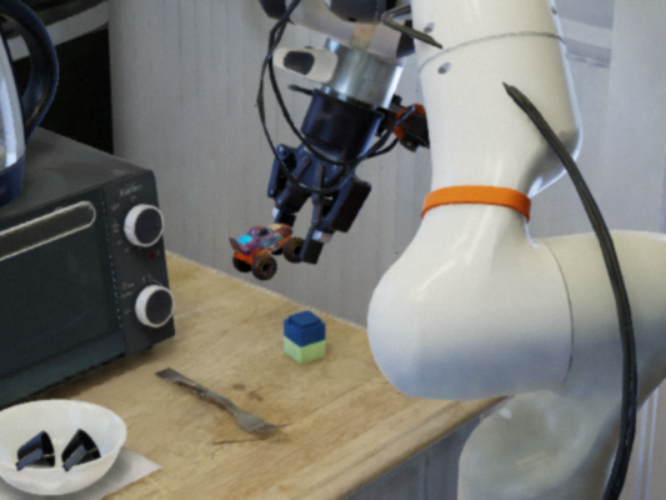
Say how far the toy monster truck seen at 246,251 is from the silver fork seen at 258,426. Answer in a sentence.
I'd say 20 cm.
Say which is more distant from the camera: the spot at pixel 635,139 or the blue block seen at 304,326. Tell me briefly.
Farther: the spot at pixel 635,139
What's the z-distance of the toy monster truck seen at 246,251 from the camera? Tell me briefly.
Roughly 200 cm from the viewpoint.
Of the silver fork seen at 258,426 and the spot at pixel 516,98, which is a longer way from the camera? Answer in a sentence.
The silver fork seen at 258,426 is more distant.
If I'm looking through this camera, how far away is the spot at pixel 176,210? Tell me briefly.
377 cm, roughly.
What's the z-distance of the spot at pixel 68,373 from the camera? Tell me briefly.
Looks like 193 cm.
